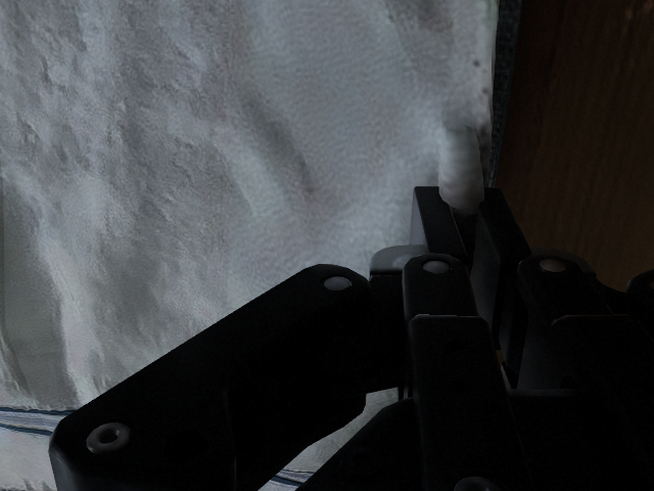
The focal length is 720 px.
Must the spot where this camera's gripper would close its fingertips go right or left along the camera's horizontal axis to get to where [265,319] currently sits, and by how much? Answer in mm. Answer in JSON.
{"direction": "left", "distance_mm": 40}

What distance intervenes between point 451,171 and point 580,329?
0.064 m

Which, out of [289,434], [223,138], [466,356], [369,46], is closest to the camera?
[466,356]

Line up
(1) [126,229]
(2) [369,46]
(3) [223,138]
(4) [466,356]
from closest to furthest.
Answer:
(4) [466,356], (2) [369,46], (3) [223,138], (1) [126,229]

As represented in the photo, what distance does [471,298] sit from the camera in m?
0.118

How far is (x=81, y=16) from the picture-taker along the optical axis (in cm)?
20.0

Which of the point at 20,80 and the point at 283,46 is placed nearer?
the point at 283,46

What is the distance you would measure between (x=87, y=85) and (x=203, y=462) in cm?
15.2

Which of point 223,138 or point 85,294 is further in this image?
point 85,294

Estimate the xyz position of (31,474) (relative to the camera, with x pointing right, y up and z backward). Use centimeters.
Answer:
(-12.2, -9.4, -29.9)

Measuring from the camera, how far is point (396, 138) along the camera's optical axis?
0.177 metres

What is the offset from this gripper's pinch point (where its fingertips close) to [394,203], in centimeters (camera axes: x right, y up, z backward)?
(-1.4, 0.6, -0.7)

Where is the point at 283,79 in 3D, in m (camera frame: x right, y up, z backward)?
(-0.011, 0.043, -0.185)

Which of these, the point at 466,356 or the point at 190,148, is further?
the point at 190,148

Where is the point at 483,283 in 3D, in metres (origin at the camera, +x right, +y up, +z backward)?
(0.033, -0.008, -0.150)

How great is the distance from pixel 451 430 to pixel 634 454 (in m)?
0.021

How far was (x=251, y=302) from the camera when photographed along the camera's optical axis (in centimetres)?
11.7

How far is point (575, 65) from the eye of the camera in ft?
0.725

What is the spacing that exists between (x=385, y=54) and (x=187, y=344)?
0.094 meters

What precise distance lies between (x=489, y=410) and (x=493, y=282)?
0.190 ft

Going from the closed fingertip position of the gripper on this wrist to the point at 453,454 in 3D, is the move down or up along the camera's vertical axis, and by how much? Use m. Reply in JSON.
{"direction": "down", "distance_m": 0.028}

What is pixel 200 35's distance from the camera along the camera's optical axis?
188 mm

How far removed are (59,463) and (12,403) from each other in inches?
8.11

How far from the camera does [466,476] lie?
7.8cm

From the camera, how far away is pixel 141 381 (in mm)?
98

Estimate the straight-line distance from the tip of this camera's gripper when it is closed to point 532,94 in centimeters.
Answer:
7.6

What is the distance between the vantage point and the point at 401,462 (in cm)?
8.9
